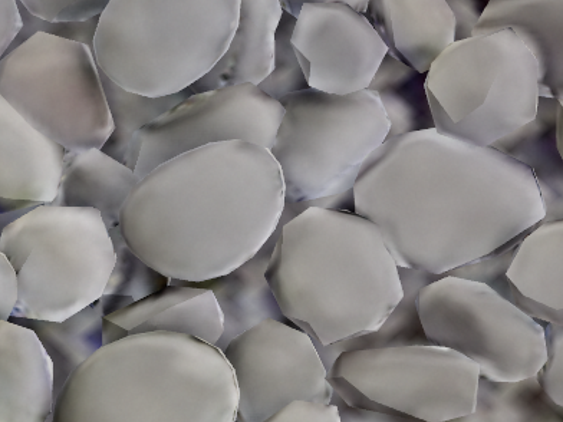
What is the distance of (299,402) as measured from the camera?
19.56 inches

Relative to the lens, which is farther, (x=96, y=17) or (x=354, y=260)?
(x=96, y=17)

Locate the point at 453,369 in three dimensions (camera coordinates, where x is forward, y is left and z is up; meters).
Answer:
(0.503, -0.035, -0.032)

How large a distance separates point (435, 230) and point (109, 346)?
80 millimetres

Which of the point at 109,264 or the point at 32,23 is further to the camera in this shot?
the point at 32,23

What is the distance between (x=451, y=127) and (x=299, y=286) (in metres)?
0.06

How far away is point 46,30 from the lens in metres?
0.56

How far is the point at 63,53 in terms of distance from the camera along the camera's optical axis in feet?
1.75

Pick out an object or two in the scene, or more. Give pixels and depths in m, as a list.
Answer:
- pebble (141, 19): 0.523 m

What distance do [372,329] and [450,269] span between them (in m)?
0.02

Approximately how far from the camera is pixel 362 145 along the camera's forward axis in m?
0.54

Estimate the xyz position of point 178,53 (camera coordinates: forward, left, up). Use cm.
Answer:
(52.1, 2.2, 3.3)

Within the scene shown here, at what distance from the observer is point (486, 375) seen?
510 millimetres

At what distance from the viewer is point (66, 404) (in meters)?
0.48

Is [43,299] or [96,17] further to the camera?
[96,17]

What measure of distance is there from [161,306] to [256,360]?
0.074ft

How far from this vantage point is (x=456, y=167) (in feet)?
1.76

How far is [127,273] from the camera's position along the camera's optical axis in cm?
51.0
